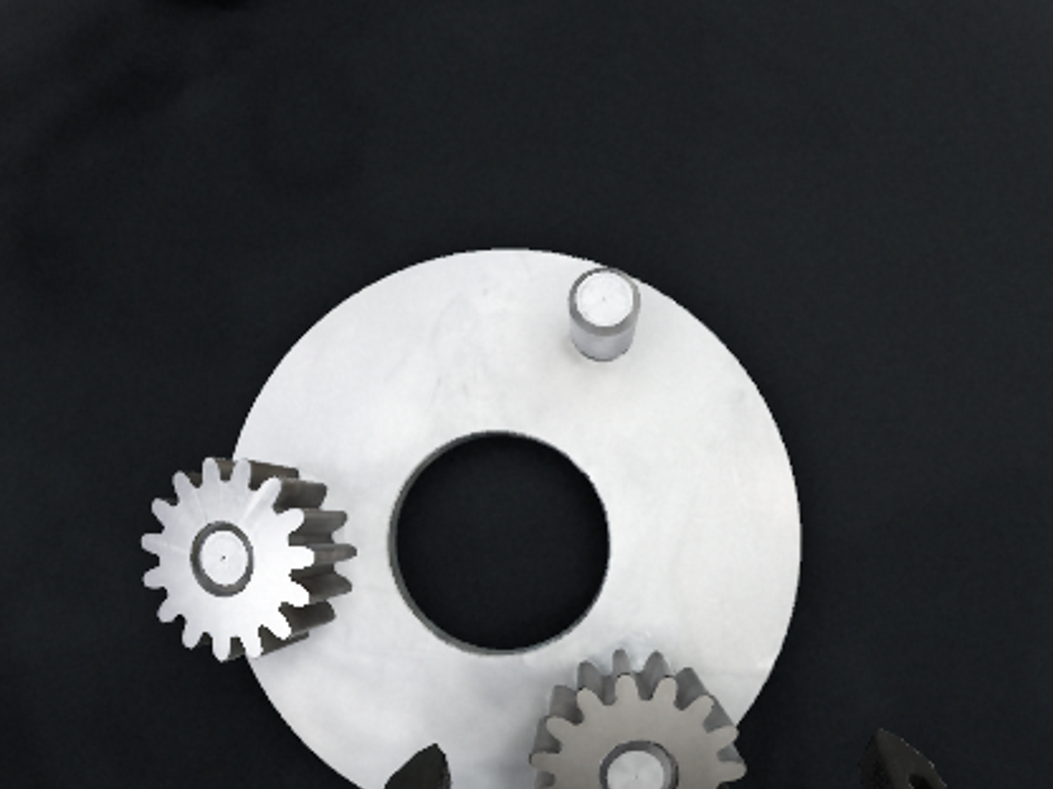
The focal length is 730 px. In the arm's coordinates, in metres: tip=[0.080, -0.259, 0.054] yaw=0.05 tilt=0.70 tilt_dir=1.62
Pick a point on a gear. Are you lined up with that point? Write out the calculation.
Gear: at (664, 719)
Spot straight below the gripper: (651, 718)
Gap right in the image ≈ 0.002 m
Gap up in the image ≈ 0.000 m
Image right, in the arm's axes = (cos(yaw), sin(yaw)) = (cos(0.05), sin(0.05)) = (0.999, 0.050)
Image up, in the arm's axes = (-sin(yaw), cos(yaw)) = (-0.050, 0.999)
Move = gap right × image right + gap up × image up = 0.002 × (0.999, 0.050) + 0.000 × (-0.050, 0.999) = (0.002, 0.000) m
New position = tip + move = (0.080, -0.259) + (0.002, 0.000) = (0.082, -0.259) m
Length of the move = √(0.002² + 0.000²) = 0.002 m
Lined up (within 0.02 m)? 0.002 < 0.02, so yes
